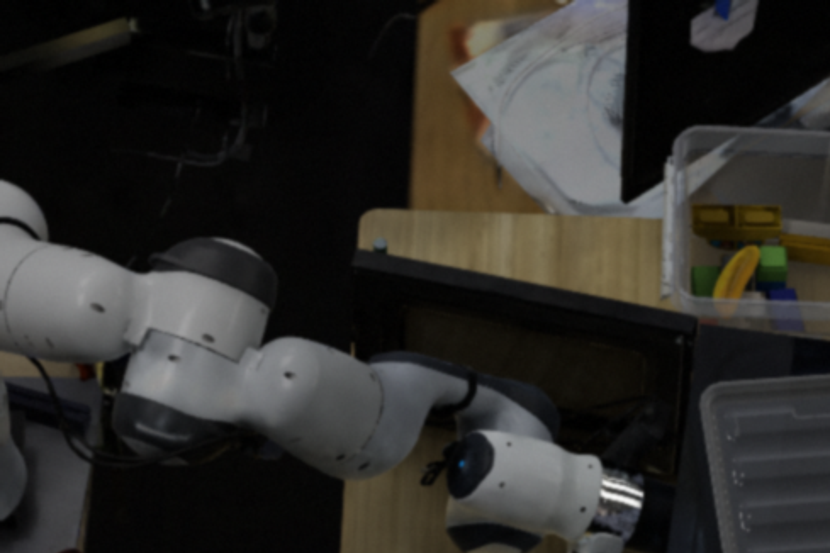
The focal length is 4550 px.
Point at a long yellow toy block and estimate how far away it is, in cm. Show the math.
Pixel: (734, 234)
Edges: (692, 226), (782, 228)
Span in pixels = √((782 - 692)² + (228 - 226)²) = 90 px
Actual span ≈ 9.6 cm
Distance from the camera = focal length × actual span / span in pixels = 4550 × 9.6 / 90 = 485.3 cm
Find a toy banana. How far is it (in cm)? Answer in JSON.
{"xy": [725, 287], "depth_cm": 479.7}
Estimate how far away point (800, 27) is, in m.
4.890
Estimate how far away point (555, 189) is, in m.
5.145
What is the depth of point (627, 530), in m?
4.433
